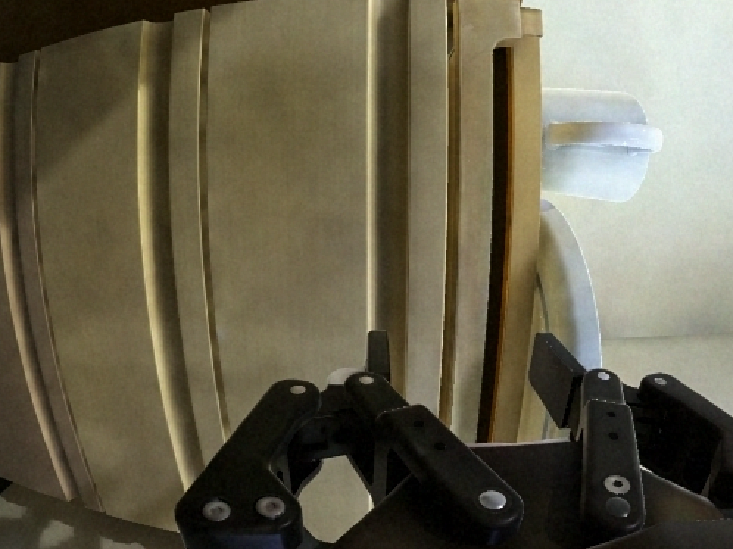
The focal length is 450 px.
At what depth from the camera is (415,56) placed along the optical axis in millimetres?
220

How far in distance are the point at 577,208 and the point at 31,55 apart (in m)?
1.033

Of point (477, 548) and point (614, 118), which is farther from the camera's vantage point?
point (614, 118)

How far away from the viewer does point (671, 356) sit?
34.28 inches

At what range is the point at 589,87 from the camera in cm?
88.9

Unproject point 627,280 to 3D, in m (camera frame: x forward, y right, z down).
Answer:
(0.982, 0.652, 0.017)

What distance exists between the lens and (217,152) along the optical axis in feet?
0.781

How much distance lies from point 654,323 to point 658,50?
70.9 centimetres

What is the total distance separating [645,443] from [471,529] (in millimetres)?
84

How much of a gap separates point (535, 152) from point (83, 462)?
16.33 inches

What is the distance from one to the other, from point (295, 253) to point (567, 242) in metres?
0.159

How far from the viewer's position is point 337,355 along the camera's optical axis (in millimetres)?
260

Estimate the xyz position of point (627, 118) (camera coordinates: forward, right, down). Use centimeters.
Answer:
(27.1, 18.9, -11.3)

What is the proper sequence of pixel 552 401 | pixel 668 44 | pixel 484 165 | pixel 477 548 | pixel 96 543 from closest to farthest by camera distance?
pixel 477 548 < pixel 552 401 < pixel 484 165 < pixel 96 543 < pixel 668 44

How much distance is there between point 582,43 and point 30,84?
1.061 m

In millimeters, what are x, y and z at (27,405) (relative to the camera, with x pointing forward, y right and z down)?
(294, -291, 113)

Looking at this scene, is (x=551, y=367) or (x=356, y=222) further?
(x=356, y=222)

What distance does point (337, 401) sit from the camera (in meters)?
0.120

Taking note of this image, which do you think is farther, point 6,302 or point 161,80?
point 6,302

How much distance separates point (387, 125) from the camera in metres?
0.240

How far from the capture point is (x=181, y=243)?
25.2 centimetres

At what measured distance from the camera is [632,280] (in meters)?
0.981

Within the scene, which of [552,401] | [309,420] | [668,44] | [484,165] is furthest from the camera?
[668,44]
